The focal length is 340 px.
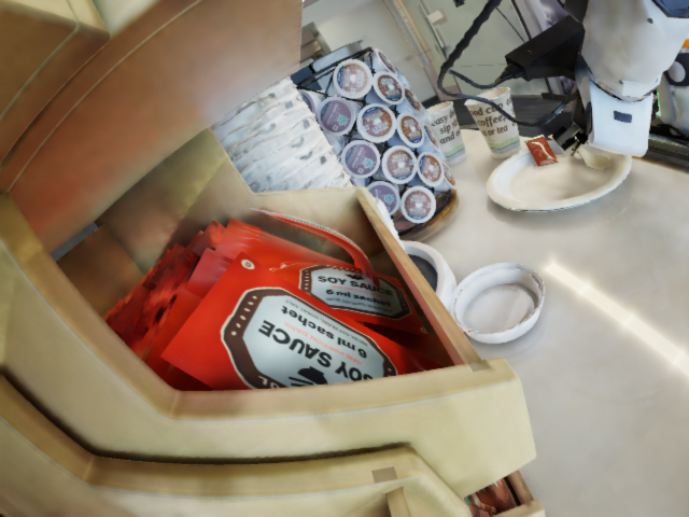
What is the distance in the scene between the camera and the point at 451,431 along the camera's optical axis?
2.49 inches

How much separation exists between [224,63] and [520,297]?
12.20 inches

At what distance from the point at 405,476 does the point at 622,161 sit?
18.78 inches

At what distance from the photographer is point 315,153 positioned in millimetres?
235

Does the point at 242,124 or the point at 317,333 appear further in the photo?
the point at 242,124

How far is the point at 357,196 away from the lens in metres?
0.199

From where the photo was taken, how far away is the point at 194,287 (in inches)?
4.64

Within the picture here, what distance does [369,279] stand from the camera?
0.537ft

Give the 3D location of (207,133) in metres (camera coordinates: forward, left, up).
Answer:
(0.173, 0.077, 0.070)

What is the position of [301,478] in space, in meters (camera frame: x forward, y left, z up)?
(0.054, 0.008, -0.040)

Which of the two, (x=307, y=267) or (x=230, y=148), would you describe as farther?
(x=230, y=148)

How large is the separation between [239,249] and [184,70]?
0.359 feet

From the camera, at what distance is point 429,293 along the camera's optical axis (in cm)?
9.7

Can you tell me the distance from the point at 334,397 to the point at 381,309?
0.086 meters

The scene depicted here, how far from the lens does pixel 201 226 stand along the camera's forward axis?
0.195 m

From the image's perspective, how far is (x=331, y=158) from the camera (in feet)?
0.815

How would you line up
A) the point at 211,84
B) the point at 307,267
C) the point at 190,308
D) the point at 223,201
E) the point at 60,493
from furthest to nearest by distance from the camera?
1. the point at 223,201
2. the point at 307,267
3. the point at 190,308
4. the point at 211,84
5. the point at 60,493
